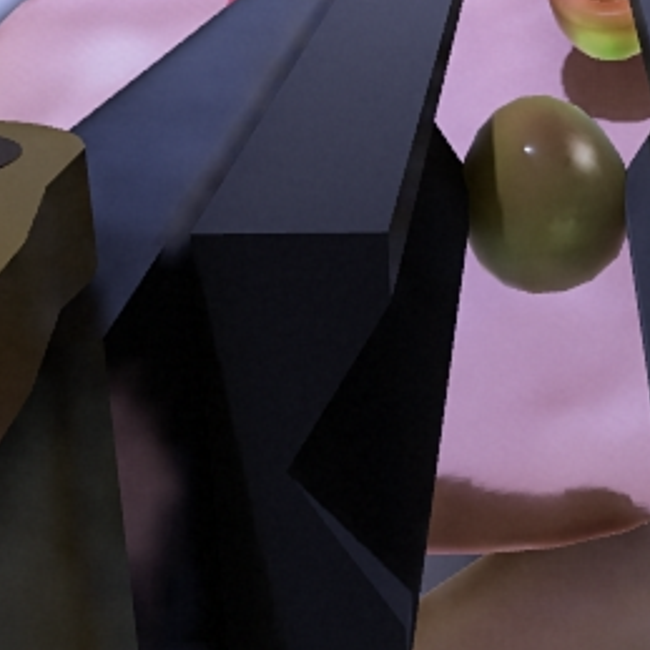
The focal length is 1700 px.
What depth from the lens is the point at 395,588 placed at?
2.83 inches

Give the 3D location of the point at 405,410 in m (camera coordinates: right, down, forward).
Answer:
(0.004, 0.004, 0.086)

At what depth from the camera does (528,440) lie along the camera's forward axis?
0.16 m

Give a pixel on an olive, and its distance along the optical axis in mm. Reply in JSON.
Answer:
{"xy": [530, 186], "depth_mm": 124}

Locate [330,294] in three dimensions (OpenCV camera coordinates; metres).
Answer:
(0.000, -0.001, 0.066)

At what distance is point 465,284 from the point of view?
0.18 meters

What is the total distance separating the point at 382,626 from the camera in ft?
0.23

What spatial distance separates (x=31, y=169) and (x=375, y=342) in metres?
0.04

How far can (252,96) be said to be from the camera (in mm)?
82

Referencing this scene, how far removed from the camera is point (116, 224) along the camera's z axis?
64mm

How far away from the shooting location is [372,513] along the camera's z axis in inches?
2.93

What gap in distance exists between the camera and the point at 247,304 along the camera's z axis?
0.07 metres
